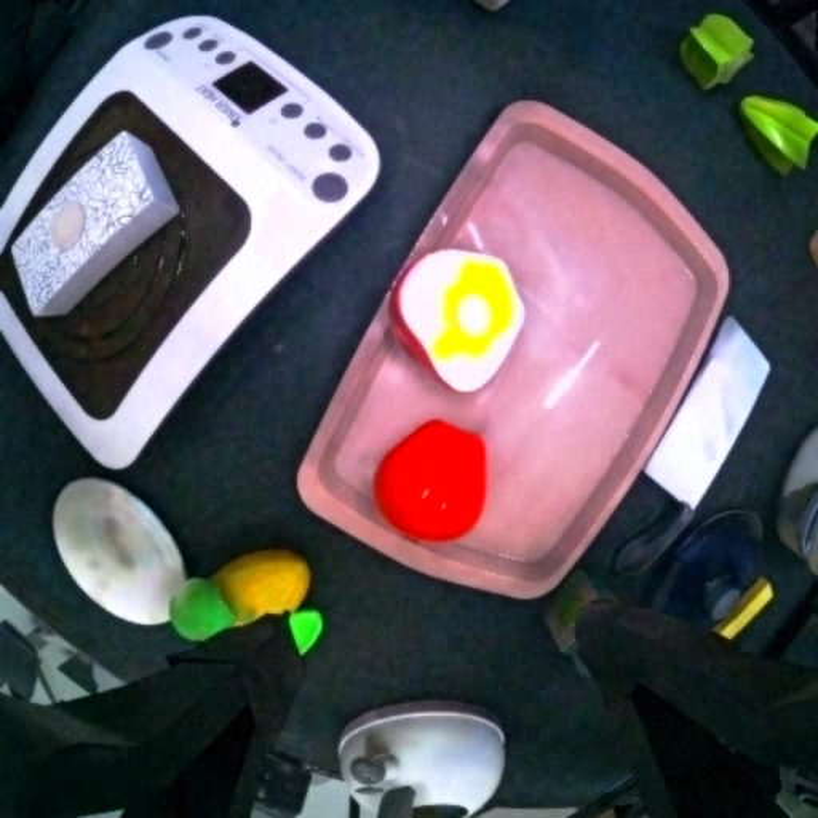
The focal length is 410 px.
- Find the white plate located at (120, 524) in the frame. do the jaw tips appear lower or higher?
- lower
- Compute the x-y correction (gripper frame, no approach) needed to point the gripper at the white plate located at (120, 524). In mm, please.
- 172 mm left, 11 mm down
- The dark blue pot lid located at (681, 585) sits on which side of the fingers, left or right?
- right
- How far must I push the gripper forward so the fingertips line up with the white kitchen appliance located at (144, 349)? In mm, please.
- 52 mm
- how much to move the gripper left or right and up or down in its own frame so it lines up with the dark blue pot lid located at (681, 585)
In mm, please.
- 166 mm right, 58 mm down
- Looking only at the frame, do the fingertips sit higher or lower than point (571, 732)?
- higher
